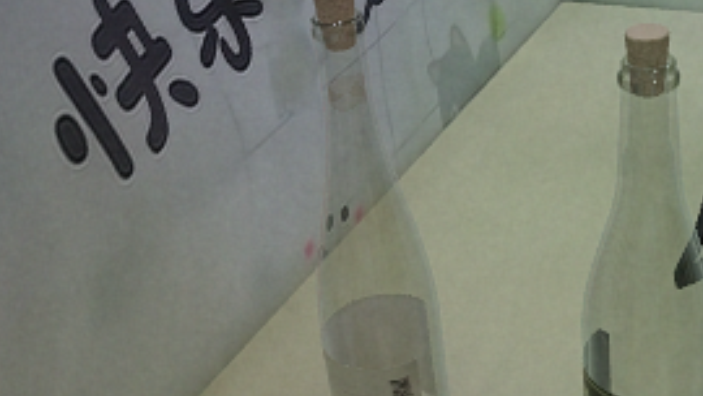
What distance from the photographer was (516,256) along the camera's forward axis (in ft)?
3.039

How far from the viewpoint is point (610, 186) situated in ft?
3.289

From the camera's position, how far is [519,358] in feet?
2.670

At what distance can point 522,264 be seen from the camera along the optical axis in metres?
0.916

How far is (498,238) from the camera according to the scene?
954 millimetres

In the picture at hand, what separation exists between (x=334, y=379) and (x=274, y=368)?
0.540 feet

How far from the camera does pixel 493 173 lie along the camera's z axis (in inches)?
41.40

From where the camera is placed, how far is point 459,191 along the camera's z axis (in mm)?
1031

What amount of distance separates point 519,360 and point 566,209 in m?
0.211

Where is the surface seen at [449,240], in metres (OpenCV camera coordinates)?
(0.085, 0.037, 0.961)

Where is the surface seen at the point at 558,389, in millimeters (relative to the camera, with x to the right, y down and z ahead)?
(146, 135, 779)

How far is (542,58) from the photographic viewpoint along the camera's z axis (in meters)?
1.265

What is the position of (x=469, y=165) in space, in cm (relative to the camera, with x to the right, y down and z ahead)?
(11.5, -3.1, 107.1)

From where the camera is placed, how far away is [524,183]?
1.027 m
